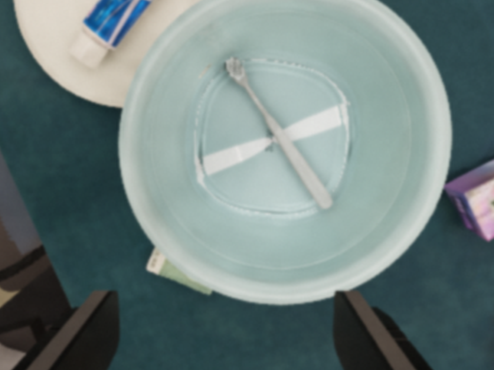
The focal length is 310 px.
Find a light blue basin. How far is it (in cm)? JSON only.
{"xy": [247, 235], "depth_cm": 31.3}
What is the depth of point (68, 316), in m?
0.095
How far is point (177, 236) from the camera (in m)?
0.257
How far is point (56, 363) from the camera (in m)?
0.071
